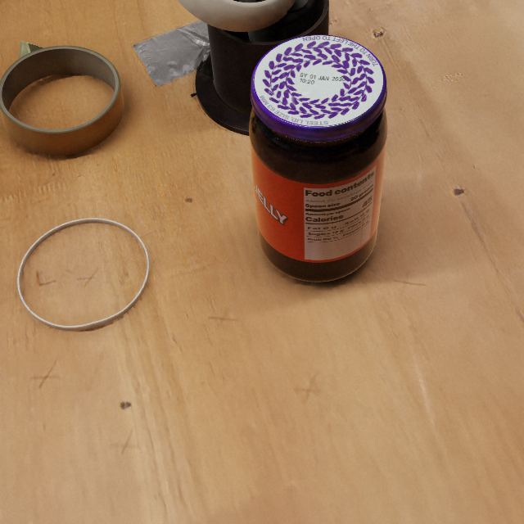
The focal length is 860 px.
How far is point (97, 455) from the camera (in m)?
0.453
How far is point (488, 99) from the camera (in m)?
0.583
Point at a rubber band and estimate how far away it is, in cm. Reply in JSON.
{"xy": [30, 250], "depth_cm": 52.7}
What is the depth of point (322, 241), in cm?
46.6
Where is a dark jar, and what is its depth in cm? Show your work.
Position in the image: (310, 198)
Opposite edges: (253, 194), (381, 194)
Apparent size = 381 - 253 = 128 px
Actual size ≈ 6.9 cm
Depth = focal length × actual size / apparent size = 860 × 6.9 / 128 = 46.4 cm
